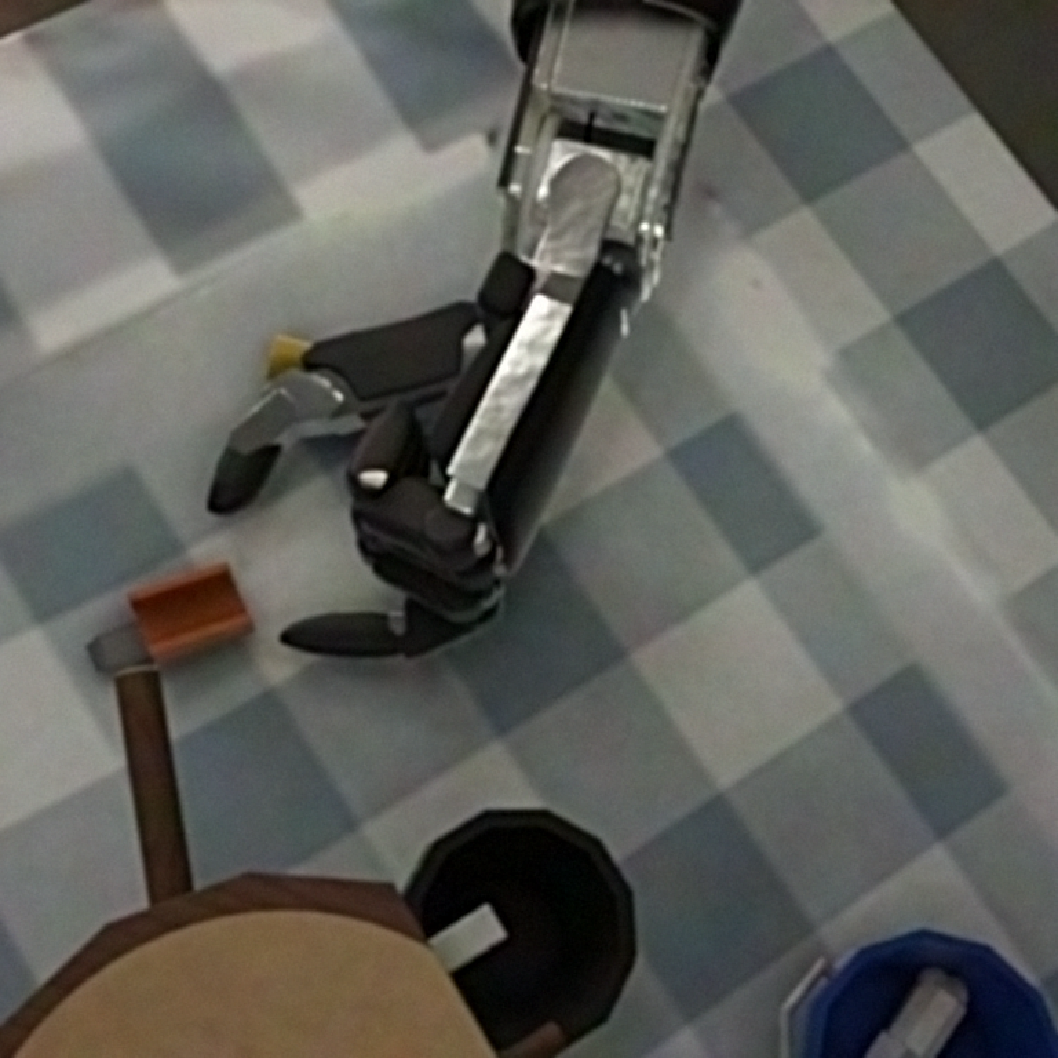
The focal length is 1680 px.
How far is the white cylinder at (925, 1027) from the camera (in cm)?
50.1
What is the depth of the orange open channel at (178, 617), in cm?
53.9
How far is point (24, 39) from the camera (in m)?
0.619
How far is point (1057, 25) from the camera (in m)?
1.633
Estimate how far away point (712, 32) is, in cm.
51.2
